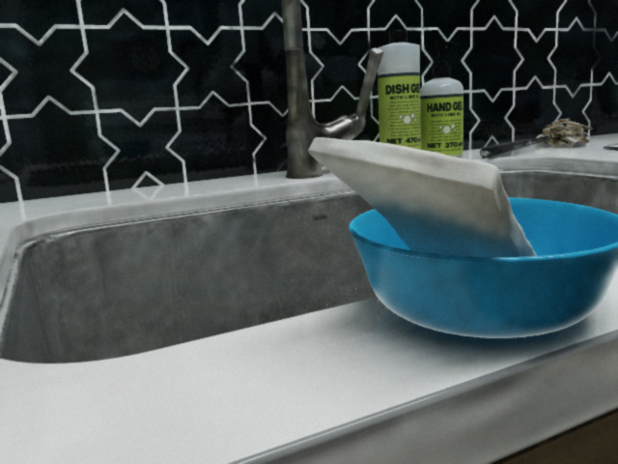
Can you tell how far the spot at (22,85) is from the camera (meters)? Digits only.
0.661
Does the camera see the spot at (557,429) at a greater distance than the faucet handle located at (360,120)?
No.
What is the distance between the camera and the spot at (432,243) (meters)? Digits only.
0.236
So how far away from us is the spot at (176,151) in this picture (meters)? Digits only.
0.757
